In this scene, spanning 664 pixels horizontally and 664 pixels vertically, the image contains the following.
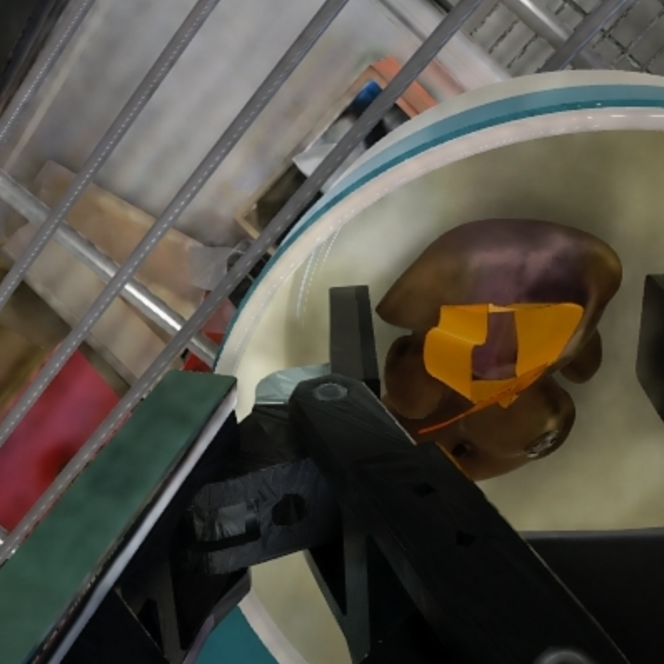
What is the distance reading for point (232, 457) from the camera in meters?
0.118

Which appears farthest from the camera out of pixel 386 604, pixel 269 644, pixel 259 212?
pixel 259 212

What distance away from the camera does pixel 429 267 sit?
163 mm

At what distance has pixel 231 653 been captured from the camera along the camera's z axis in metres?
0.169

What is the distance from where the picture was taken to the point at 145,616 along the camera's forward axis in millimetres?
104

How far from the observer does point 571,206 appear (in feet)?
0.595

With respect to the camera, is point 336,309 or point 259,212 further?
point 259,212

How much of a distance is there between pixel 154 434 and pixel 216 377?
1.5 centimetres

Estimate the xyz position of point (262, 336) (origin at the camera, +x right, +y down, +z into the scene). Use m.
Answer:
(-0.013, 0.001, 0.167)

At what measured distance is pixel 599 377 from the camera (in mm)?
196

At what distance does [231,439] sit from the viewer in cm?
11.7

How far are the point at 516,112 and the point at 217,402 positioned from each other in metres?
0.055

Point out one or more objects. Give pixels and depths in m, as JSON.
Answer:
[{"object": "brown toy", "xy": [441, 377], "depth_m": 0.160}]

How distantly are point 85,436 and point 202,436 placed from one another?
37.3 centimetres

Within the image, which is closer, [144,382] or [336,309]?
[336,309]

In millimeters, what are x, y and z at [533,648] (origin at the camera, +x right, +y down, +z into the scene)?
(17, 27, 77)

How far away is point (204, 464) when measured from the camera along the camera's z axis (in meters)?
0.113

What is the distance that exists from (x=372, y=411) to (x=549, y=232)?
0.068 metres
